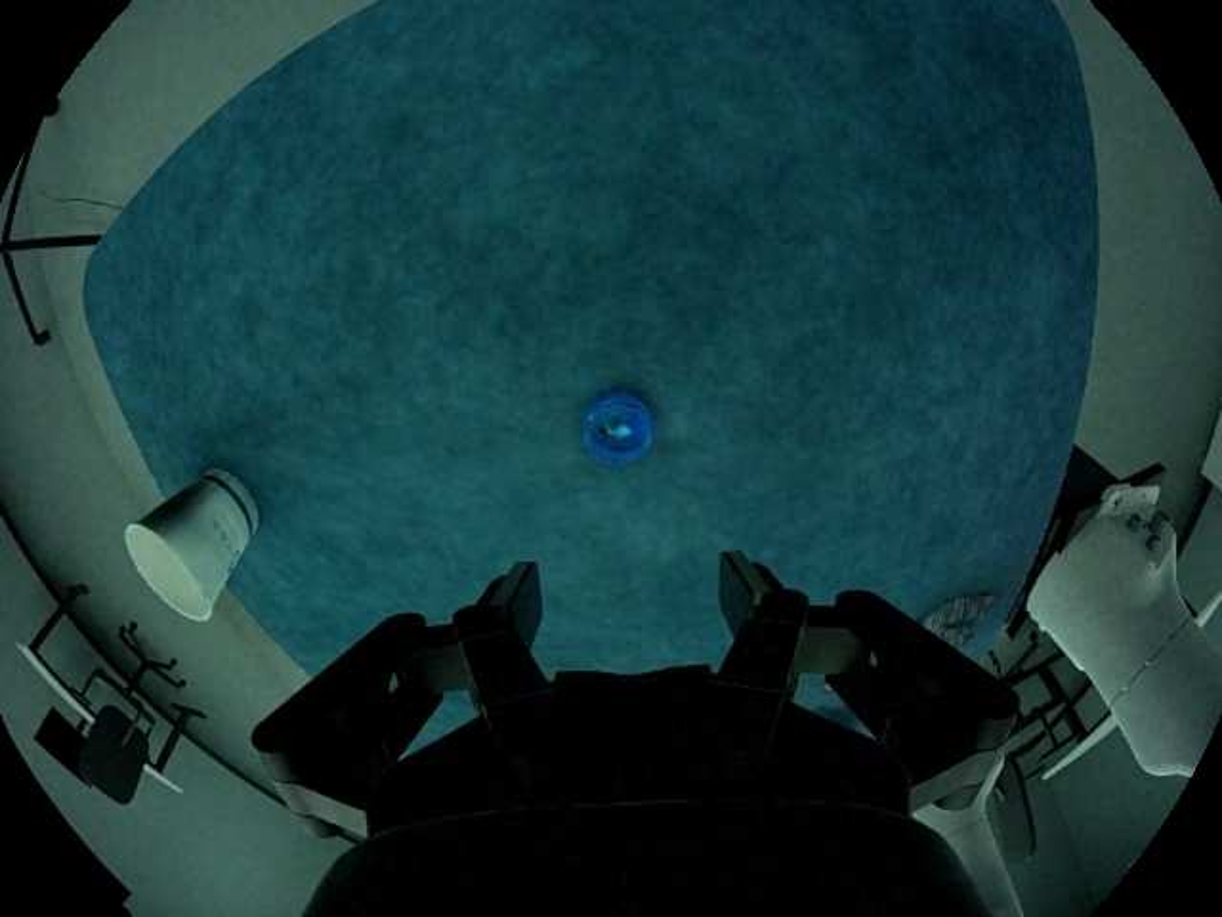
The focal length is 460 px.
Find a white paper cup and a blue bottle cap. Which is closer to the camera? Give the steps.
White paper cup: pixel (205, 511), depth ≈ 19.0 cm
Blue bottle cap: pixel (615, 438), depth ≈ 21.1 cm
Depths: 19.0 < 21.1
Closer: white paper cup
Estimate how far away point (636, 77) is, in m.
0.13
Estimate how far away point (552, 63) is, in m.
0.13
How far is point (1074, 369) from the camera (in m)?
0.19
